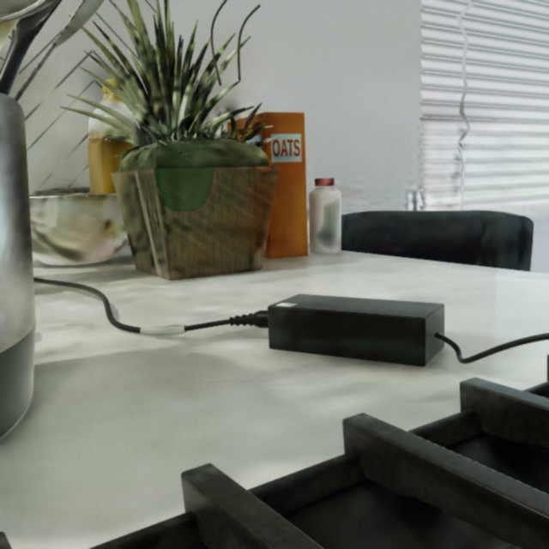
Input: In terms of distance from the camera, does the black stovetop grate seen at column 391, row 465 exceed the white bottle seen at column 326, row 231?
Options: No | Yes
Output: No
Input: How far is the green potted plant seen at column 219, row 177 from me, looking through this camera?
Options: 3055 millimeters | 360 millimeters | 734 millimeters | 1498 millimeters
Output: 734 millimeters
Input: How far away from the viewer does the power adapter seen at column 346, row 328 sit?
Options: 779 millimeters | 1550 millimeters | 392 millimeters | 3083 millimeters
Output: 392 millimeters
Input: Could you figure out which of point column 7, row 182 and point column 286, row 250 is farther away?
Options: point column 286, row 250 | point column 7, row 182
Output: point column 286, row 250
